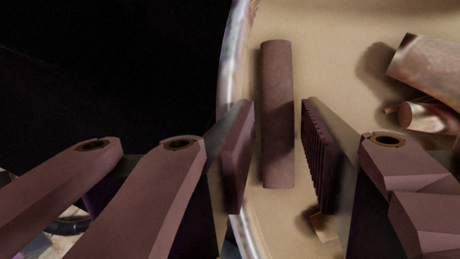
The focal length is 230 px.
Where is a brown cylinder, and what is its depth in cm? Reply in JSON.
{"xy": [282, 147], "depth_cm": 11.1}
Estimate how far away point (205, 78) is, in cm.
39.0
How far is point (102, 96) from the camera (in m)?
0.401
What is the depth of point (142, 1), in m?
0.401
